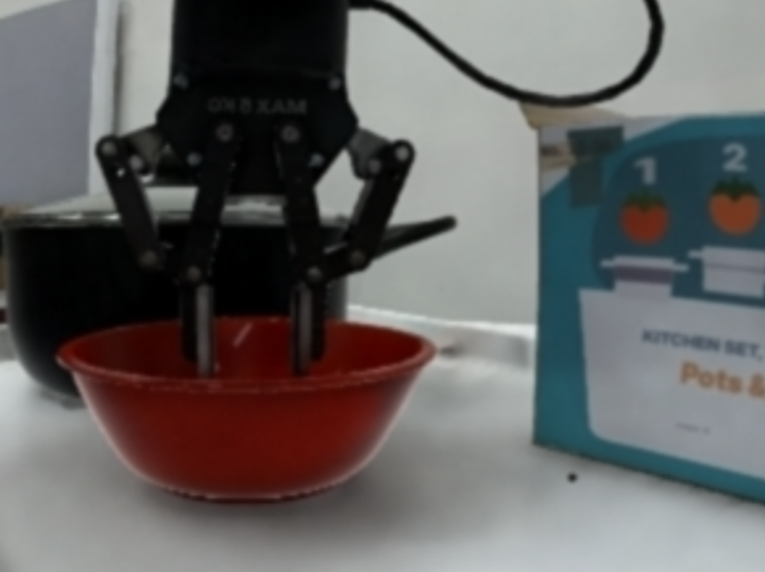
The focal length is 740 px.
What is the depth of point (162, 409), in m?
0.249
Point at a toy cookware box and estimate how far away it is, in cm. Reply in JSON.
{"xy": [761, 280], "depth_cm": 26.9}
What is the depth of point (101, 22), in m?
1.222
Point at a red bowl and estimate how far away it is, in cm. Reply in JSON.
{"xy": [265, 417], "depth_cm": 25.0}
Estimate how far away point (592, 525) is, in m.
0.267
